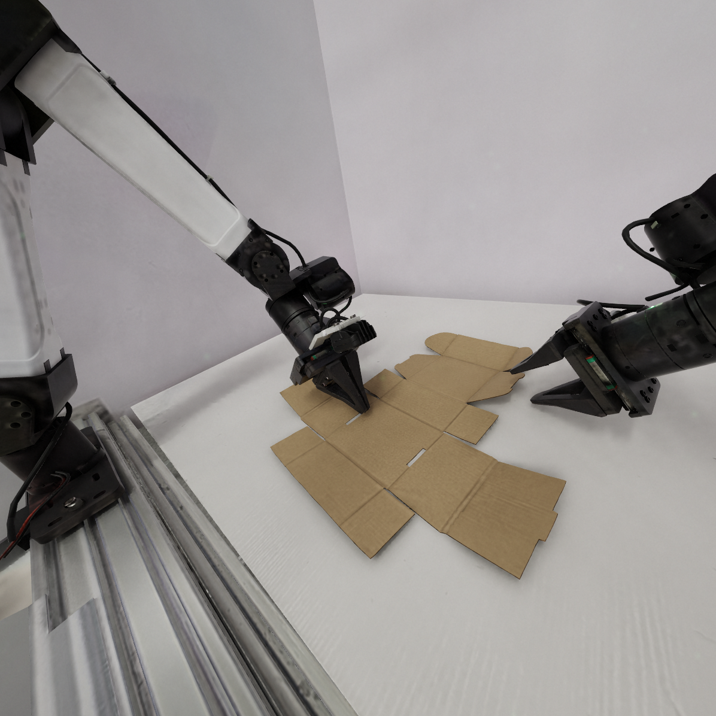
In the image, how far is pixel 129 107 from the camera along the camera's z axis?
0.245 m

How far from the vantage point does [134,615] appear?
0.654 ft

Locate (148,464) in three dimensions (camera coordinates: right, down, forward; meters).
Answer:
(-0.310, 0.157, 0.399)

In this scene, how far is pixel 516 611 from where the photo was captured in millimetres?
175

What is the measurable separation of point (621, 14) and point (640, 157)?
0.197 metres

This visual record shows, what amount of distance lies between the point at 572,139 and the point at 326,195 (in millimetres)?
566

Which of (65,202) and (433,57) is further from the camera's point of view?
(433,57)

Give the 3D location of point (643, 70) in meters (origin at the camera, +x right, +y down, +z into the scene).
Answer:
(0.434, -0.436, 0.412)

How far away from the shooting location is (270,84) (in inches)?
24.15

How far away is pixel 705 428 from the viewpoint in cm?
26.6

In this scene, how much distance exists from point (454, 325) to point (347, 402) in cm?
33.8

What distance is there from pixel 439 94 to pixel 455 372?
60.6cm

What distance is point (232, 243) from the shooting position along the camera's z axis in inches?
12.07

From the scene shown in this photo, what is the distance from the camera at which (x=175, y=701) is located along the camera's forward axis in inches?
6.19

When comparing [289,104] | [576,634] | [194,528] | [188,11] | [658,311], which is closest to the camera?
[576,634]

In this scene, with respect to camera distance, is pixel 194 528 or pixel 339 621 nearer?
pixel 339 621

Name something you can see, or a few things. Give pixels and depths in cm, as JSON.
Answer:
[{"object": "brown unfolded cardboard box", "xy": [522, 504], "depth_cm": 22.0}]

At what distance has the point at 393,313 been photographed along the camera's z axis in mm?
713
